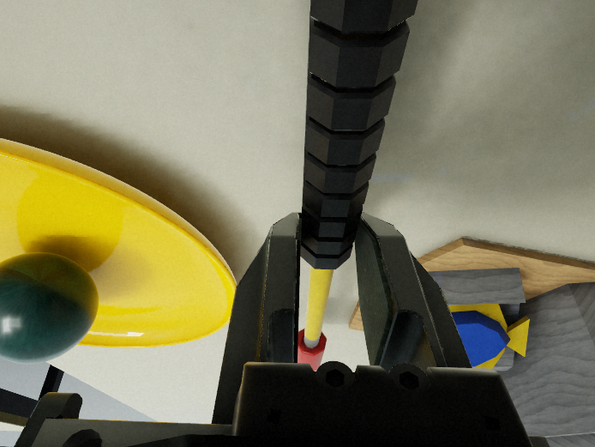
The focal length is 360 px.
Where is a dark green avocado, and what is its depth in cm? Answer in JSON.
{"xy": [40, 314], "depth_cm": 15.7}
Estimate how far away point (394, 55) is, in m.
0.07
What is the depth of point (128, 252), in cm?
19.0
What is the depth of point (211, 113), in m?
0.12
